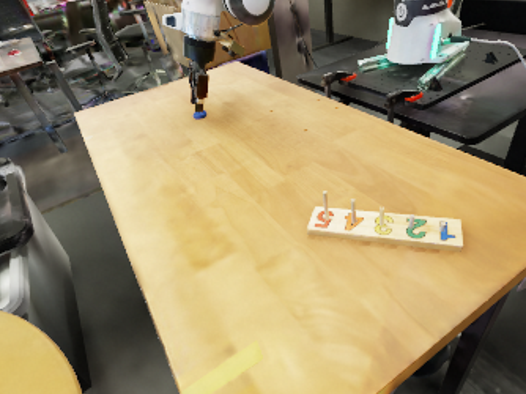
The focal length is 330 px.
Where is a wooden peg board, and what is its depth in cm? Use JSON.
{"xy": [328, 224], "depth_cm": 50.5}
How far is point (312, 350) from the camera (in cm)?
37.2
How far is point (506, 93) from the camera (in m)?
0.773
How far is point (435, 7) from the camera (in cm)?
77.8
